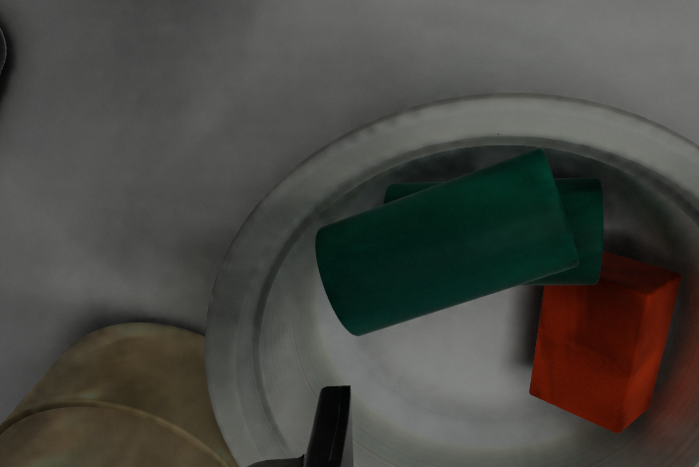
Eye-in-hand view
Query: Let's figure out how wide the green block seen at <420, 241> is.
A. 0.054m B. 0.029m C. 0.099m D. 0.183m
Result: B
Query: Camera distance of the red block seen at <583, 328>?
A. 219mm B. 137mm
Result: A
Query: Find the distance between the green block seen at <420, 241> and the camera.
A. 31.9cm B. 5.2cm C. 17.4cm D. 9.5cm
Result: C
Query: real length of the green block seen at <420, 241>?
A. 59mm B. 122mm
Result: A
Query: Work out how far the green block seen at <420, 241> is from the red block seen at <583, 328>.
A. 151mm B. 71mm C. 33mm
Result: B
